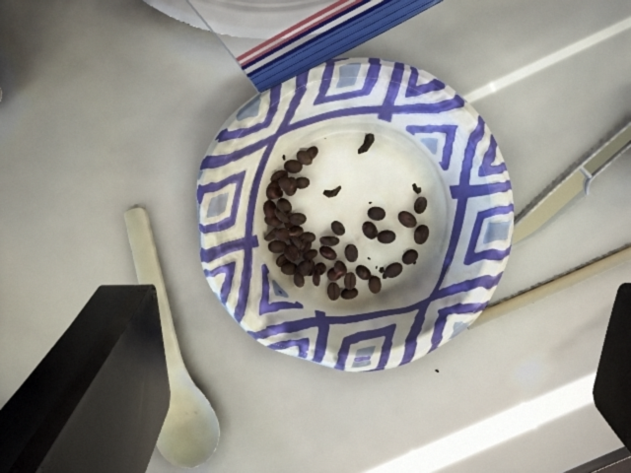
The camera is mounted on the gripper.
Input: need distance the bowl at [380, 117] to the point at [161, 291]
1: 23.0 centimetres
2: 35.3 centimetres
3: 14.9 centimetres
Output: 3
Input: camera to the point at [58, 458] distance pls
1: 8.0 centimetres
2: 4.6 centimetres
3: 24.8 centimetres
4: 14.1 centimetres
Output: 2
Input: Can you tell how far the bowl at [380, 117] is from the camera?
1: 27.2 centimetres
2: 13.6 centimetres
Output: 1
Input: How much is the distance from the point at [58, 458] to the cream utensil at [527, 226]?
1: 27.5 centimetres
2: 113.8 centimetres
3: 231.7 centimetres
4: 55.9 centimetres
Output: 1
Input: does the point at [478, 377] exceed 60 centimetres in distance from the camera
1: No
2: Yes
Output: 1
